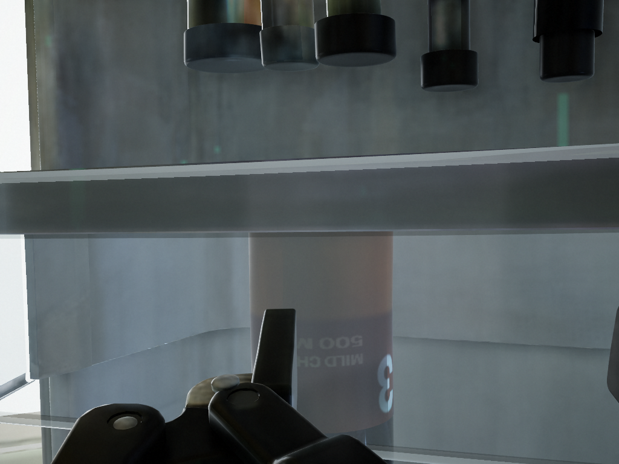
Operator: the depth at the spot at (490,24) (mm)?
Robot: 402 mm
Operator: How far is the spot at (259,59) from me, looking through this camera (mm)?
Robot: 395 mm
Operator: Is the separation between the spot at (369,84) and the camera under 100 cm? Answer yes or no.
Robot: Yes
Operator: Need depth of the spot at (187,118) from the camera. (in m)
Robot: 0.475 m
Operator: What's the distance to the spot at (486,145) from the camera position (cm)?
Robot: 40.7 cm
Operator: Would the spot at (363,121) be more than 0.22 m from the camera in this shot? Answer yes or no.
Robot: Yes
